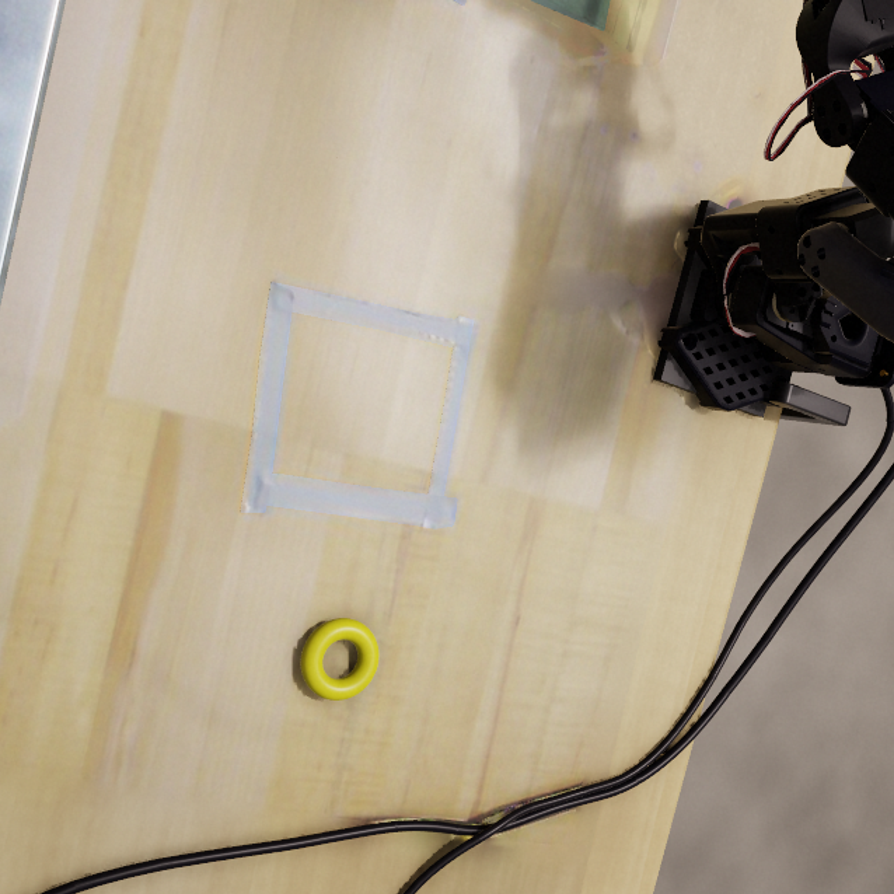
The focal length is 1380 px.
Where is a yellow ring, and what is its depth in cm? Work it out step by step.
Location: (344, 629)
Edges: (309, 689), (369, 629)
Apparent size = √((369 - 309)² + (689 - 629)²) = 85 px
Actual size ≈ 4.0 cm
Distance = focal length × actual size / apparent size = 1380 × 4.0 / 85 = 64.9 cm
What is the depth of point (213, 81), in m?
0.59
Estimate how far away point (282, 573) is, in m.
0.64
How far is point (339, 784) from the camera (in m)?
0.68
